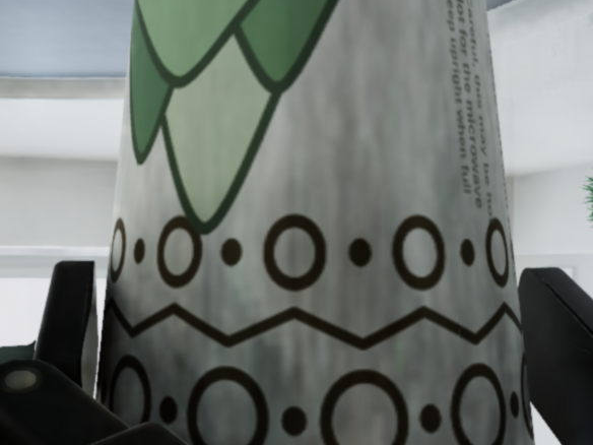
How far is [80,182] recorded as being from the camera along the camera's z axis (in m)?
1.049

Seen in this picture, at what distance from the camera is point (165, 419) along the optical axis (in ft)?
0.427

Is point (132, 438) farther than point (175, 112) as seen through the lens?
No

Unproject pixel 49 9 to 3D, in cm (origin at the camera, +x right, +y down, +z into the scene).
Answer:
(-9.7, -8.4, 34.2)

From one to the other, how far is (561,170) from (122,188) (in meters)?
1.064

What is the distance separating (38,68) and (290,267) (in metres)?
0.354

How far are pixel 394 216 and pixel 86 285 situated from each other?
0.051 meters

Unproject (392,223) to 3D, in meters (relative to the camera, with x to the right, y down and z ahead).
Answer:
(0.014, 0.000, 0.129)

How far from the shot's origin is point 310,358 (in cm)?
12.5

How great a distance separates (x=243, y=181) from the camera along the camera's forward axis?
0.129 metres

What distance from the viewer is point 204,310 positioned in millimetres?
129

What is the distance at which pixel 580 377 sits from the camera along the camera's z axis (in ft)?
0.477

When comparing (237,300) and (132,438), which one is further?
(237,300)

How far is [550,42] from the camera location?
506mm

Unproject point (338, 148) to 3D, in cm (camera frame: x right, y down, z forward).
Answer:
(0.6, -1.1, 12.9)

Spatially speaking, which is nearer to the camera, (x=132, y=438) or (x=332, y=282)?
(x=132, y=438)

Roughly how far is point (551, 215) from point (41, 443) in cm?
112.0

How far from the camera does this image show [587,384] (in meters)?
0.143

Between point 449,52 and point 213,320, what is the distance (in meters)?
0.054

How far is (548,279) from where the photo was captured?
0.161 meters
